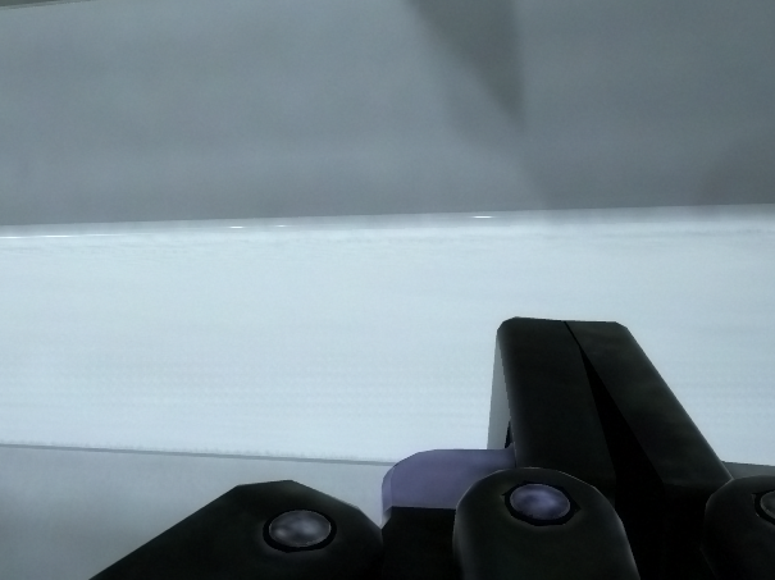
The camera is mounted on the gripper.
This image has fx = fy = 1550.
How big is the sideways gap from the hand to the surface at <293, 295>, and which way? Use a full sentence. -> The lateral offset of the surface at <293, 295> from the gripper fingertips is 2.6 cm to the left.
How far is the surface at <293, 295> in front of your fingers, counting only the direction they point? Use a full sentence. -> Only counting the approach direction, the surface at <293, 295> is forward of the fingertip plane by 9.0 cm.
